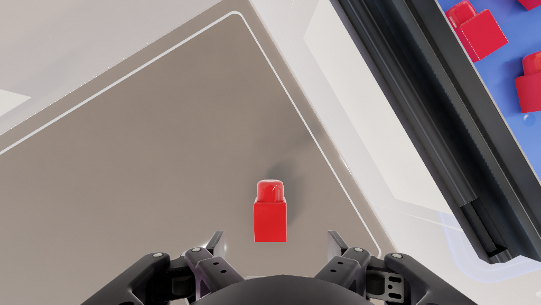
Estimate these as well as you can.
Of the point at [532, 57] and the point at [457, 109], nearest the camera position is the point at [457, 109].
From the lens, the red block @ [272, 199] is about 0.253 metres away.
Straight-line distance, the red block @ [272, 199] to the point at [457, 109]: 0.175 metres.
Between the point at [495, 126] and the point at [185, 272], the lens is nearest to the point at [495, 126].
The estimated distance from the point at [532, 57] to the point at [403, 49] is 0.248 metres.
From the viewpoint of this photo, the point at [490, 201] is 0.117 metres away.
